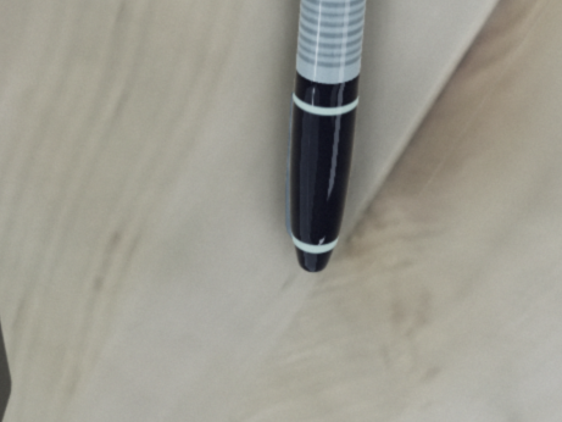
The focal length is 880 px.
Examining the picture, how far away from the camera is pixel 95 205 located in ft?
0.66

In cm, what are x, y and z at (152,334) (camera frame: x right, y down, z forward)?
(-3.4, 3.2, 22.9)

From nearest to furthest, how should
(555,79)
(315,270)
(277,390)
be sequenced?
1. (555,79)
2. (315,270)
3. (277,390)

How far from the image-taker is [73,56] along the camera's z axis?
17.7 cm

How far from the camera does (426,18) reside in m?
0.17

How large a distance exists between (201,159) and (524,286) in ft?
0.27

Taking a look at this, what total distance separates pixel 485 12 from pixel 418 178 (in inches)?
1.60

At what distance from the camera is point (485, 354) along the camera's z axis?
8.96 inches

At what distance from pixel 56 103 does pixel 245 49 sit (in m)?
0.04

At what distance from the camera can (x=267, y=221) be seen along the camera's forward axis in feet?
0.67

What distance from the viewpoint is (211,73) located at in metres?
0.18

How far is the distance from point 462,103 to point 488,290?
0.05 meters

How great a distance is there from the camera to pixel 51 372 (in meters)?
0.24

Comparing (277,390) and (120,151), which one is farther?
(277,390)

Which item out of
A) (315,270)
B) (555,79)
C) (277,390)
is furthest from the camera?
(277,390)

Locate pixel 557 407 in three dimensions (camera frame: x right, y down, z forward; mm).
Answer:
(74, 53, 240)

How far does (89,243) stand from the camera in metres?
0.21

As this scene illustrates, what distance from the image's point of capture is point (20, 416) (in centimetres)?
25.3

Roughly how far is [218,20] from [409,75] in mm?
40

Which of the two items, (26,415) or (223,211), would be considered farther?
(26,415)

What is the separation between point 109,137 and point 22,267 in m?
0.05

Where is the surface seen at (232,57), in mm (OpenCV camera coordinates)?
(-10, -31, 176)
